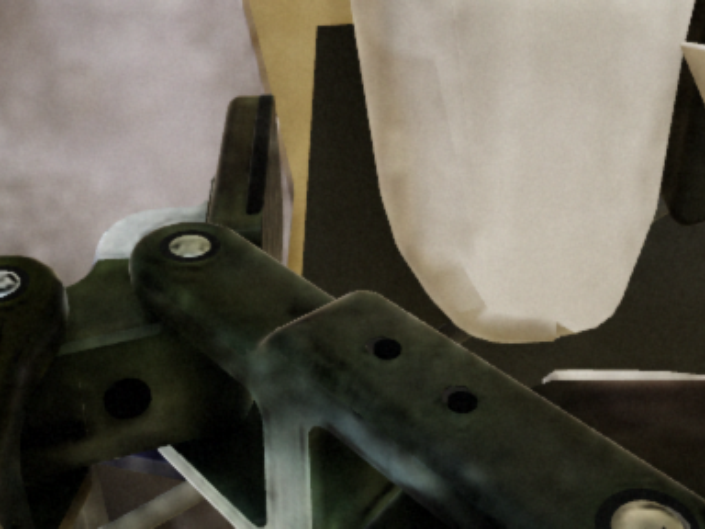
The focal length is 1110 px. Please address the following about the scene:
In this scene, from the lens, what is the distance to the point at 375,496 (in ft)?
0.345

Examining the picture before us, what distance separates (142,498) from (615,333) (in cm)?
17.0

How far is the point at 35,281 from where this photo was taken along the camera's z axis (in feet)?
0.354

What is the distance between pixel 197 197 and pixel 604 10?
0.143m

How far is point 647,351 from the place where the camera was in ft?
1.198

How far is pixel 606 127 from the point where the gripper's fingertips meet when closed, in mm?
63

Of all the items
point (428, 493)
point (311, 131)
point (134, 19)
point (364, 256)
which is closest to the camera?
point (428, 493)

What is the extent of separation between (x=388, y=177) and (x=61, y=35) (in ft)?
0.346

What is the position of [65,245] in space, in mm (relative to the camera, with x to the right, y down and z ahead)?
(-85, -6, 328)

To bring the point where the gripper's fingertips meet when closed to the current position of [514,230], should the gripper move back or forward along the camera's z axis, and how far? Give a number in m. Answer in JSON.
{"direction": "forward", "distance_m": 0.072}

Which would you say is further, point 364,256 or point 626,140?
point 364,256

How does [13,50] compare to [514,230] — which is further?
[13,50]

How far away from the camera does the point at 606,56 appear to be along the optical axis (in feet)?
0.724

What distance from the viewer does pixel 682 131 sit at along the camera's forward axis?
245 mm

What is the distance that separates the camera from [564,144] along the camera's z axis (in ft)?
0.757

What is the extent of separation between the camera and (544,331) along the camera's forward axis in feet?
0.843

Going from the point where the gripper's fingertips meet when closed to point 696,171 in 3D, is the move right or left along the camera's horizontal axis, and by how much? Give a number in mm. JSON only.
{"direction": "right", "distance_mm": 43}

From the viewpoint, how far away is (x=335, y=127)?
0.322m

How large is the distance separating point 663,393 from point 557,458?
22mm

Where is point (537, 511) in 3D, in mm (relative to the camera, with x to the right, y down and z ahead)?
(13, 17, 76)

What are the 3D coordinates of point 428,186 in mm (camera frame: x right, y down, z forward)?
(16, -17, 237)

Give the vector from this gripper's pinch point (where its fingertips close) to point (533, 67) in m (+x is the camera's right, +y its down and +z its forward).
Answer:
(0.004, -0.018, 0.052)

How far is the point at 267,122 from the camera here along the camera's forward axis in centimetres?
14.3

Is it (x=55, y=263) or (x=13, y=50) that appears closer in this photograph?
(x=13, y=50)

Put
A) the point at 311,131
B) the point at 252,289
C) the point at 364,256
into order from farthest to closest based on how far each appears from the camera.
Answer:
the point at 364,256
the point at 311,131
the point at 252,289

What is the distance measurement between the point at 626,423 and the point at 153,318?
0.048 m

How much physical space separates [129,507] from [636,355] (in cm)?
18.0
